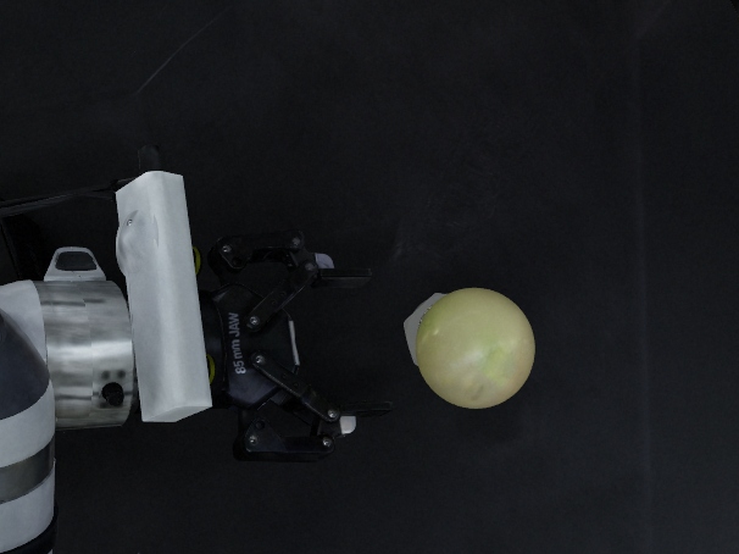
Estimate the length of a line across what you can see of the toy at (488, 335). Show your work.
Real size ~ 7.1 cm
Edges: (423, 375), (524, 313)
Size in pixels = sqrt((524 - 423)**2 + (375 - 313)**2) = 119 px
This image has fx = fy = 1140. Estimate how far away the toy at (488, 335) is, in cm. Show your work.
Depth = focal length * real size / size in pixels = 1140 * 7.1 / 119 = 68.0 cm
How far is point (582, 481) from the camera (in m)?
0.832
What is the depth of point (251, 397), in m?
0.709
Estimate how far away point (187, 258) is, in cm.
62.0
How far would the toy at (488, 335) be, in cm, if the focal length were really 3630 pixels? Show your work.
Depth = focal length * real size / size in pixels = 3630 * 7.1 / 119 = 216.6 cm
